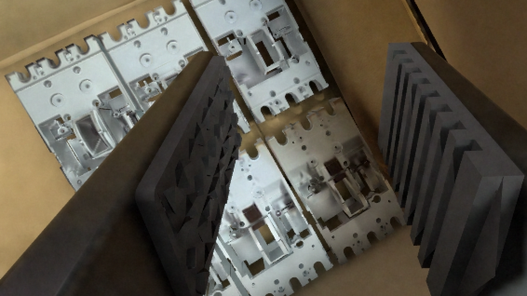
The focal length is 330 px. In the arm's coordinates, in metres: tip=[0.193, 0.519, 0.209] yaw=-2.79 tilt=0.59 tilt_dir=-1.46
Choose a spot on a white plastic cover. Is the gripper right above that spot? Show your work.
White plastic cover: pixel (165, 60)
Where the gripper would land: (265, 118)
Error right in the picture ≈ -0.085 m
Error up in the picture ≈ 0.051 m
Picture right, in the arm's axes = (cos(yaw), sin(yaw)) = (cos(-2.79), sin(-2.79)) = (-0.939, -0.344)
Picture up, in the arm's axes = (-sin(yaw), cos(yaw)) = (0.344, -0.939)
Move = error right * picture right + error up * picture up = -0.085 * (-0.939, -0.344) + 0.051 * (0.344, -0.939) = (0.097, -0.019) m
Target = tip + move = (0.193, 0.519) + (0.097, -0.019) = (0.290, 0.500) m
Distance to move = sqrt(0.097^2 + (-0.019)^2) = 0.099 m
Lined up (within 0.02 m)? 0.099 >= 0.02, so no
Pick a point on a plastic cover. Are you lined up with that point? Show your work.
Plastic cover: pixel (335, 138)
Where the gripper would land: (265, 118)
Error right in the picture ≈ 0.059 m
Error up in the picture ≈ -0.020 m
Picture right, in the arm's axes = (cos(yaw), sin(yaw)) = (cos(-2.79), sin(-2.79)) = (-0.939, -0.344)
Picture up, in the arm's axes = (-sin(yaw), cos(yaw)) = (0.344, -0.939)
Move = error right * picture right + error up * picture up = 0.059 * (-0.939, -0.344) + (-0.020) * (0.344, -0.939) = (-0.062, -0.002) m
Target = tip + move = (0.193, 0.519) + (-0.062, -0.002) = (0.131, 0.517) m
Distance to move = sqrt((-0.062)^2 + (-0.002)^2) = 0.062 m
Lined up (within 0.02 m)? 0.062 >= 0.02, so no
